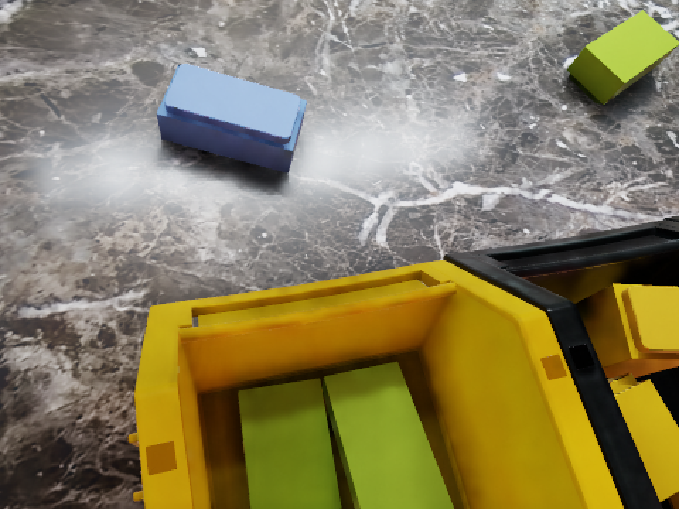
Measure the spot at pixel (316, 252) to the blue toy brick at (197, 113), straight line. In centimeters, please.
Answer: 8.2 cm
So how far away from us is the blue toy brick at (197, 113) in this picture? In centimeters, please.
Answer: 22.9 cm
what depth is the green toy brick at (365, 396) at
In centimeters, please.
Answer: 19.7 cm
How far from the camera would you say the spot at pixel (634, 508) is? In centimeters, please.
Answer: 13.9 cm
